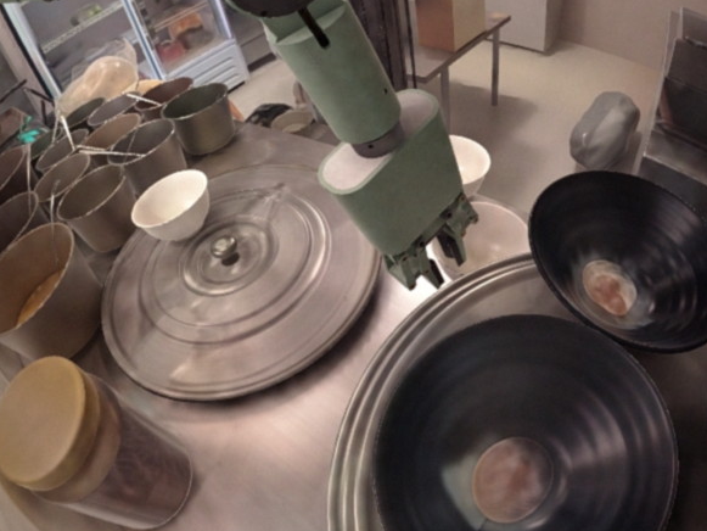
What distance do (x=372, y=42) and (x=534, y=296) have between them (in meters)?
0.968

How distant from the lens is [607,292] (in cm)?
32.8

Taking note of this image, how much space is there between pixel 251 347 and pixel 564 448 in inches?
12.58

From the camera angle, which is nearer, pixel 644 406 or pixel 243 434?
pixel 644 406

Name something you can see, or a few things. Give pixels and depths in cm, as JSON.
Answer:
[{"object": "jar", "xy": [144, 473], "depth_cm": 30.1}, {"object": "black bowl", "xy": [504, 446], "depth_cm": 26.6}]

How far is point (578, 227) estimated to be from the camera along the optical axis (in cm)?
35.1

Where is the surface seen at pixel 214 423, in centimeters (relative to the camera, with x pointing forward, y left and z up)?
(41.9, 14.6, -16.7)

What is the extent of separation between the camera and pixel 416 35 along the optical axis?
5.407ft

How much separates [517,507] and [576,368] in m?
0.099

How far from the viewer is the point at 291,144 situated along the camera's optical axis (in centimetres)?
73.3

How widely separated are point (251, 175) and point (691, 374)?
0.617 meters

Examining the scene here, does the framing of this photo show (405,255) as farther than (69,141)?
No

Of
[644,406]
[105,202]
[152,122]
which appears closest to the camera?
[644,406]

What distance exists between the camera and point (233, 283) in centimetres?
50.4

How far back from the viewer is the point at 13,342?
420 mm

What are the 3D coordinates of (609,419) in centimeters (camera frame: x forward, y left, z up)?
(23.7, -17.0, -9.8)

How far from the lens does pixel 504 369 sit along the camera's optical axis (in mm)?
273

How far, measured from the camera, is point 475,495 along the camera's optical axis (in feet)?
0.812
